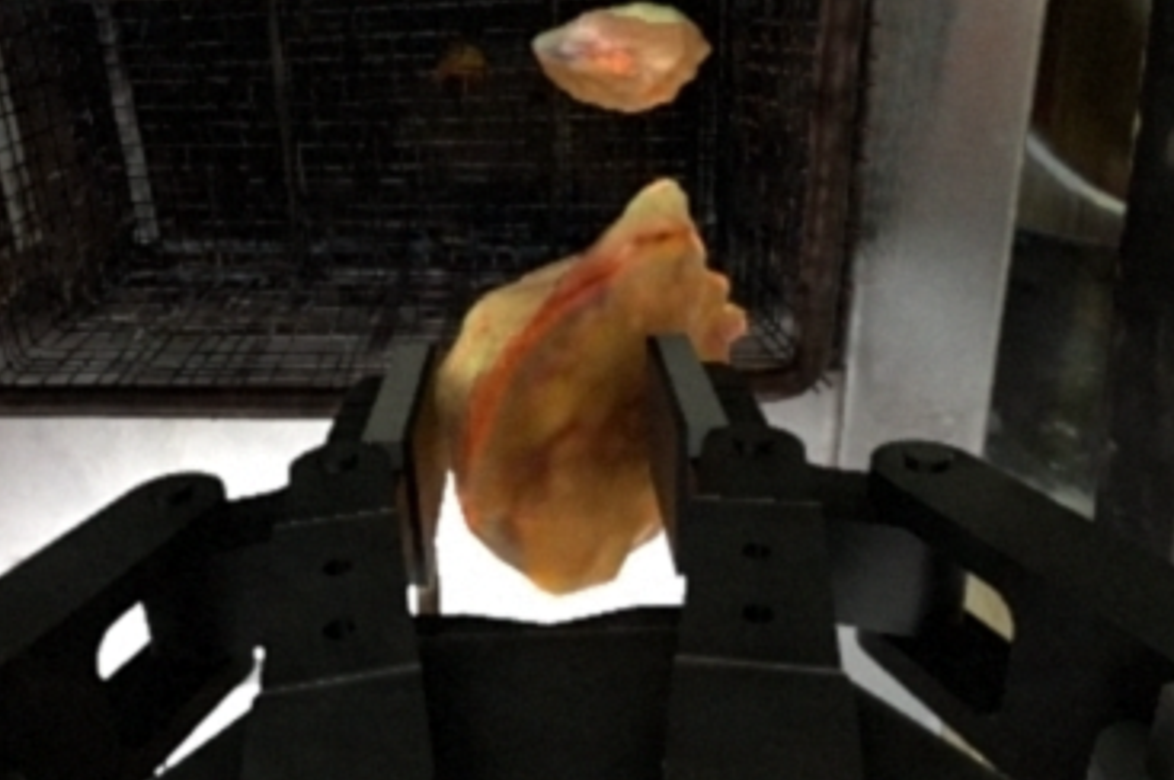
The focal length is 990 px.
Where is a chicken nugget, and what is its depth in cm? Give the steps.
Position in the image: (602, 65)
Edges: (553, 81), (700, 33)
Size in the image = √((700 - 553)² + (81 - 33)²) = 155 px
Actual size ≈ 5.3 cm
Distance from the camera = focal length · actual size / size in the image = 990 · 5.3 / 155 = 33.9 cm
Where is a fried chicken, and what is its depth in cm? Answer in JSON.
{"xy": [555, 369], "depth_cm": 14.2}
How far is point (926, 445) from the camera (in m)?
0.11
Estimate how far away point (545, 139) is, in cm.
36.9
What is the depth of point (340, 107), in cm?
37.6
